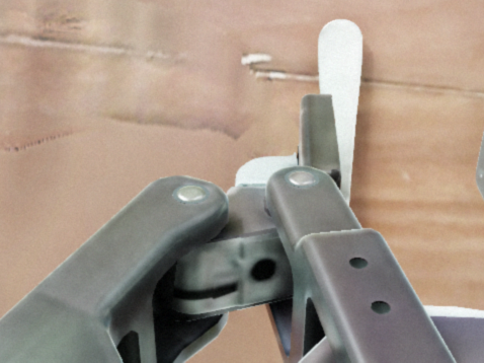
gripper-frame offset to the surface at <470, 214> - right by 3 cm, down by 4 cm and forward by 3 cm
